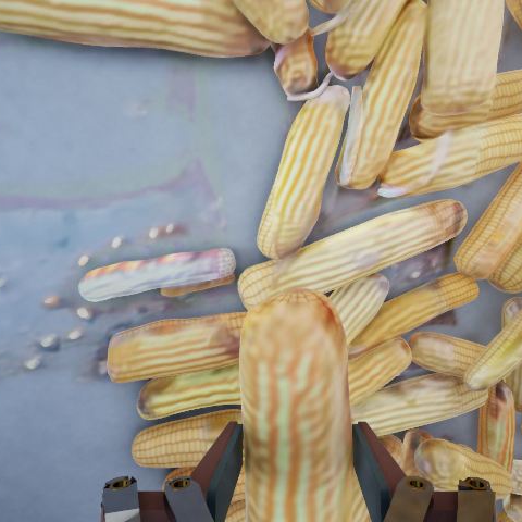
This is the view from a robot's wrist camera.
Query: In image terms, is the thin white cob near x=140, y=272 left of the end effector? Answer in JSON.
Result: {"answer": true}
Query: Give the depth of the thin white cob near x=140, y=272 relative to the camera. Give it in centimetres. Answer in JSON.
Result: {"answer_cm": 28.4}
Query: How much left-right adjustment before the fingers are lined up with the golden yellow ear near x=443, y=297, in centimetres? Answer in JSON. Use signs: + is right.
Result: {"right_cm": 15.7}
Query: If the gripper moves 20 cm in the direction it points, is it still short of the yellow ear near x=276, y=226, or not? Answer in JSON.
Result: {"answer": false}
